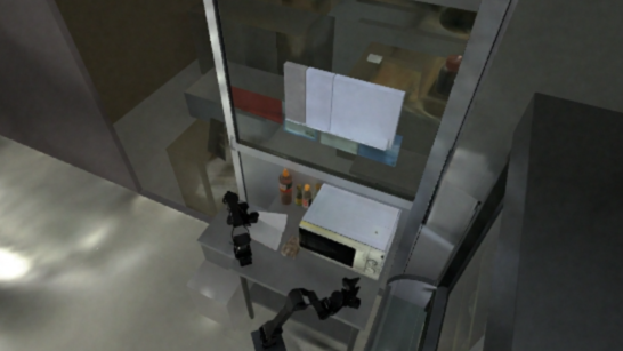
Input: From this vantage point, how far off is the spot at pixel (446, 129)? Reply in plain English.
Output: Looks like 162 centimeters.
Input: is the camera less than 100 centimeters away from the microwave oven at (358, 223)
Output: no
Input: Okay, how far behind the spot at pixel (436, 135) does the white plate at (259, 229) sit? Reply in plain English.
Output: by 49 centimeters
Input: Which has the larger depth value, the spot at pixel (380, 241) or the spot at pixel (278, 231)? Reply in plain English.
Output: The farther one is the spot at pixel (278, 231).
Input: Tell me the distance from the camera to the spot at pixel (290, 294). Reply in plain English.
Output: I'd estimate 161 centimeters.
